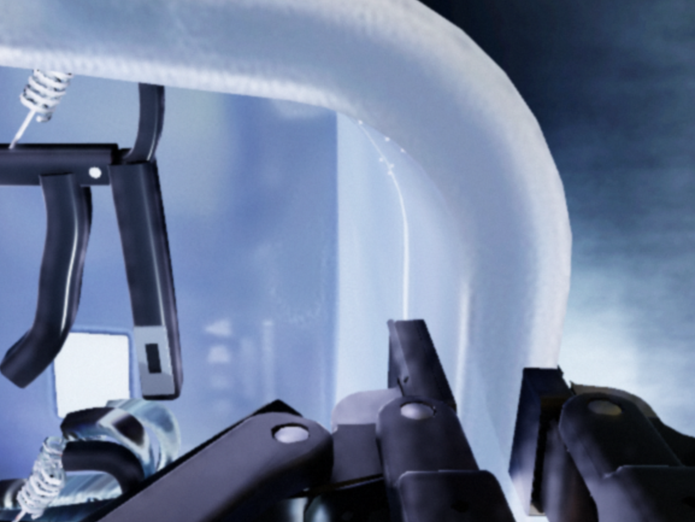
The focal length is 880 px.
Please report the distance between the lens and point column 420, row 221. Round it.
About 17 cm from the camera.
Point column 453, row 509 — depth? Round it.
9 cm or so.
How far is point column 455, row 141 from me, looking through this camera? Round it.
13 cm from the camera.
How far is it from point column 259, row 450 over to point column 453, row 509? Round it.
3 cm or so.
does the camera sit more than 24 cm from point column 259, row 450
no
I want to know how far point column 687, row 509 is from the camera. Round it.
I'd estimate 10 cm.
